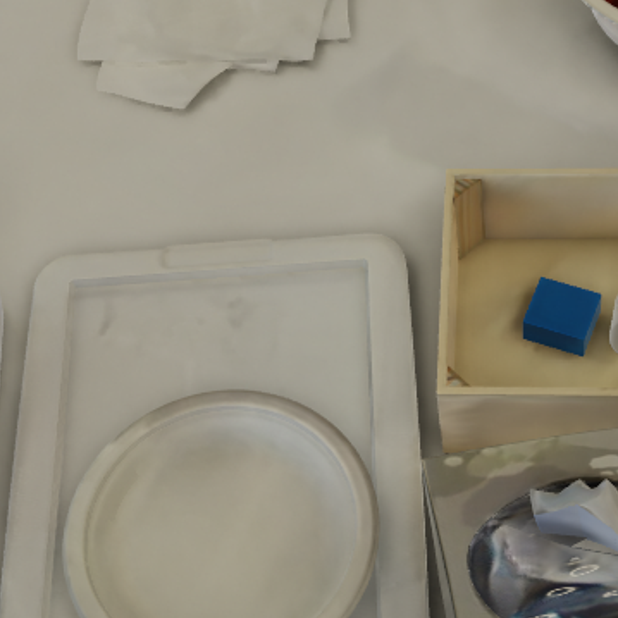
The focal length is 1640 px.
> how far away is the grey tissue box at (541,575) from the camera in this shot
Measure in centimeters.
About 64.6 cm.
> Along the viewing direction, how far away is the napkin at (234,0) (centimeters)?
The depth is 99.4 cm.
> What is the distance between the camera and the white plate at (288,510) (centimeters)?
The camera is 80.7 cm from the white plate at (288,510).
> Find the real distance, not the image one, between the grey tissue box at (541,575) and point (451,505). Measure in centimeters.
My estimate is 4.6 cm.
